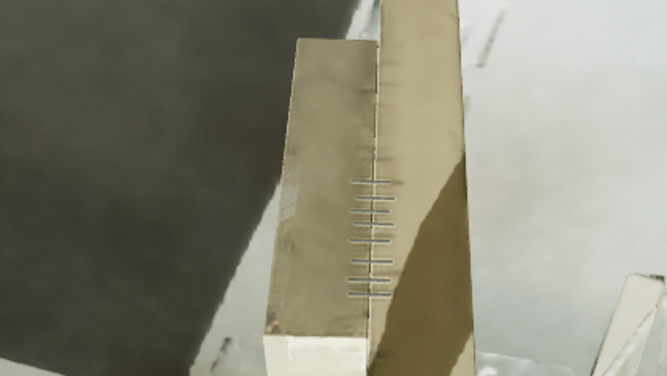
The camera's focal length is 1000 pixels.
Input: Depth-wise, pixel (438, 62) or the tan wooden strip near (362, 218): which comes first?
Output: the tan wooden strip near (362, 218)
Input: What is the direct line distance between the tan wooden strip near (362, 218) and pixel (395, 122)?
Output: 1.4 inches
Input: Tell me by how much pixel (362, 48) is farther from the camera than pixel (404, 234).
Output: 1.9 inches
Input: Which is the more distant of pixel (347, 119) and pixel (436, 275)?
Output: pixel (347, 119)
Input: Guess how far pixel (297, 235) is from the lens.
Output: 9.7 inches
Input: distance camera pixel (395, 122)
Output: 10.8 inches
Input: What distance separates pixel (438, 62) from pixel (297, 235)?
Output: 3.0 inches
